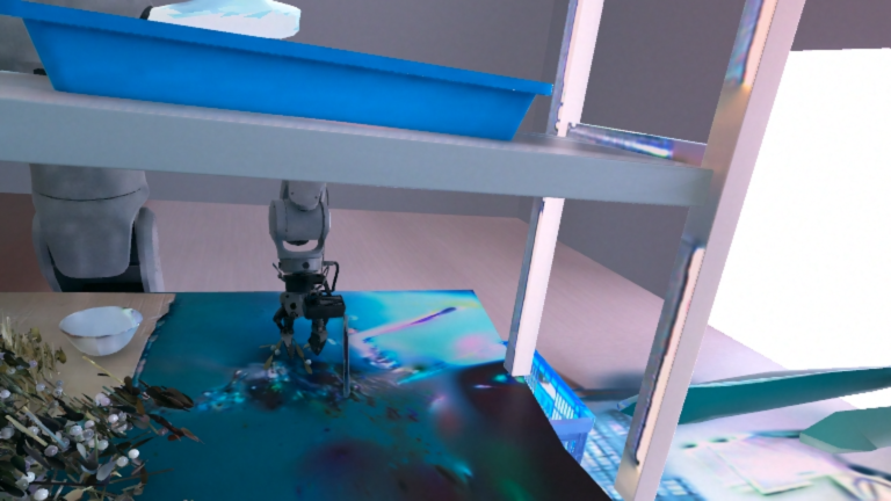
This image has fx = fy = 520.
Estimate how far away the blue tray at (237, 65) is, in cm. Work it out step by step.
Actual span ≈ 45.5 cm
Opposite edges: (32, 44), (523, 119)
Span in the image = √((523 − 32)² + (119 − 44)²) = 497 px
Distance = focal length × actual span / span in the image = 520 × 45.5 / 497 = 47.6 cm
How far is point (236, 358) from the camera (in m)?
0.946
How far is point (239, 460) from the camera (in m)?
0.703
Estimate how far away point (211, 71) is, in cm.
47.4
